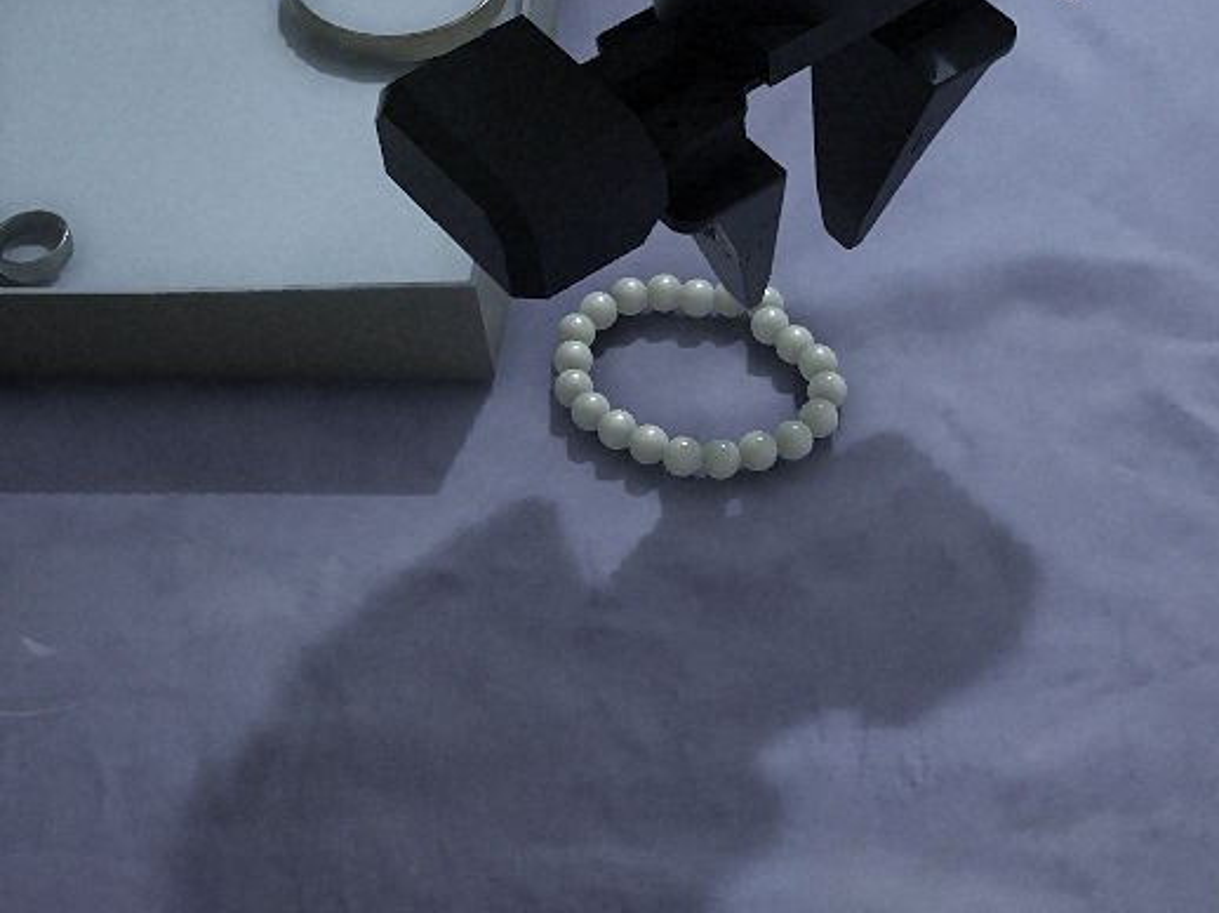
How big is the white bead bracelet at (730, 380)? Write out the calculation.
Real span: about 7.7 cm
Endpoints: (555, 364), (847, 391)
Span in the image = sqrt((847 - 555)^2 + (391 - 364)^2) = 293 px
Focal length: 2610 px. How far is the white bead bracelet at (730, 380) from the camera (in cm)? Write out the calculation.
Depth = focal length * real span / span in the image = 2610 * 7.7 / 293 = 68.6 cm
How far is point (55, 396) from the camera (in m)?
0.69
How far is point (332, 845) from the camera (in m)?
0.60
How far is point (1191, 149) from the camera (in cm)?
73.6
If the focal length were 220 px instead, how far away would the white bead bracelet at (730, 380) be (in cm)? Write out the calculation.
Depth = focal length * real span / span in the image = 220 * 7.7 / 293 = 5.8 cm
